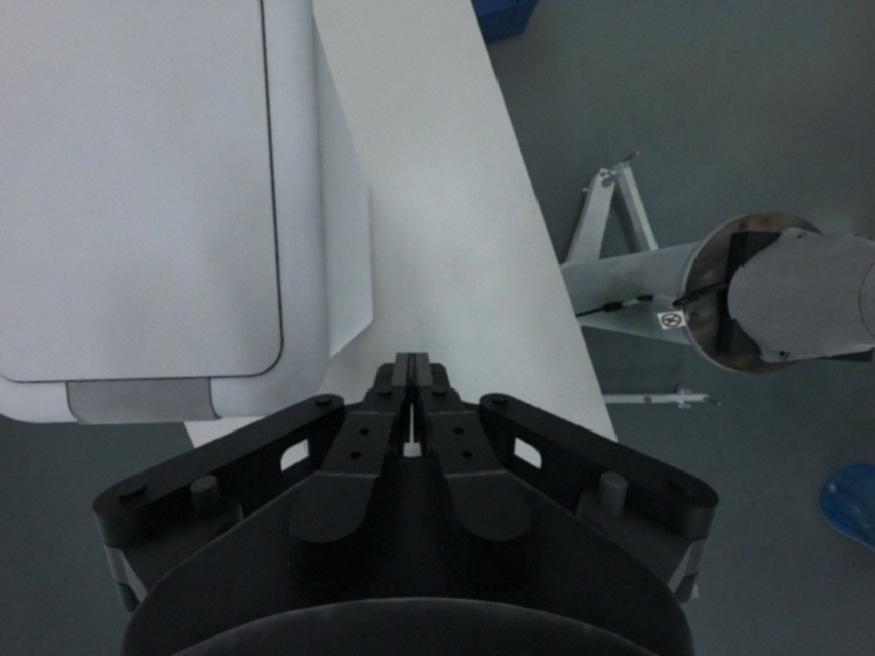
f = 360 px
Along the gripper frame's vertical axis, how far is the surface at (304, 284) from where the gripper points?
0.034 m up
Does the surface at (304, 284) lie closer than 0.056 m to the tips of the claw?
No
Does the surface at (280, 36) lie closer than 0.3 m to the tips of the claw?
Yes
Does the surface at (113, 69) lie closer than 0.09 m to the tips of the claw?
No
